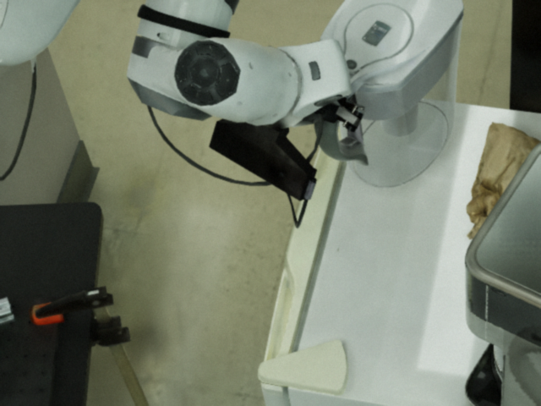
the water filter pitcher at column 393, row 133 depth (from camera):
2.08 meters
depth reading for the spot at column 306, row 187:
1.87 meters
foreground pick, the spot at column 343, row 64 vs the spot at column 67, row 355:
the spot at column 343, row 64
estimated depth of the spot at column 516, row 28:
2.19 meters
the spot at column 14, row 72 distance from lens:
2.96 meters
sensor-to-spot at column 264, row 92 distance:
1.76 meters
estimated depth of the spot at column 244, row 74:
1.73 meters
